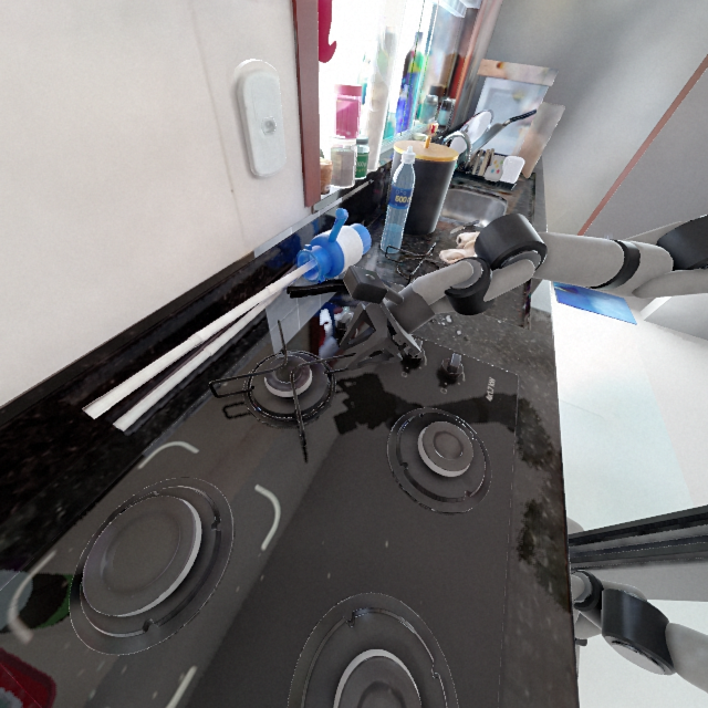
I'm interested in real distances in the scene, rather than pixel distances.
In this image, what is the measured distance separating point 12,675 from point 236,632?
17.4cm

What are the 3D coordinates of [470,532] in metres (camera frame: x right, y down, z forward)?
(0.138, 0.212, 0.315)

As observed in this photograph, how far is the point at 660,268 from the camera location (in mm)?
344

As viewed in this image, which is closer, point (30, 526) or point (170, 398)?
point (30, 526)

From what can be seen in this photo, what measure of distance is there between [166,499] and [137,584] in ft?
0.223

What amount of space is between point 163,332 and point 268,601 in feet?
1.135

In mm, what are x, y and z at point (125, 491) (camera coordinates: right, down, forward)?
(-267, 161, 311)

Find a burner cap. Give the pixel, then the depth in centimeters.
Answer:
[141,572], 24.2 centimeters

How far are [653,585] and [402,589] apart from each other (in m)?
0.715

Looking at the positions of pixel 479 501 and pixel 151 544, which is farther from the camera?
pixel 479 501

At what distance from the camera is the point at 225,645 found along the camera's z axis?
240 millimetres

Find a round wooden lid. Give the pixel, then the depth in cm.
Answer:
(439, 152), 76.3 cm

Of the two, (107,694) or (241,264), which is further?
(241,264)

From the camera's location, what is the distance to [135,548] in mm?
253

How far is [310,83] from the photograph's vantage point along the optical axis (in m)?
0.466

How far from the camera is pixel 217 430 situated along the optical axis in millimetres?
368

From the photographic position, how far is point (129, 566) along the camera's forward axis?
244 millimetres

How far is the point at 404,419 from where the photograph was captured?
1.311 feet

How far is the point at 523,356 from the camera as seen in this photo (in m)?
0.526

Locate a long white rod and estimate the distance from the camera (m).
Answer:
[225, 336], 0.471 m
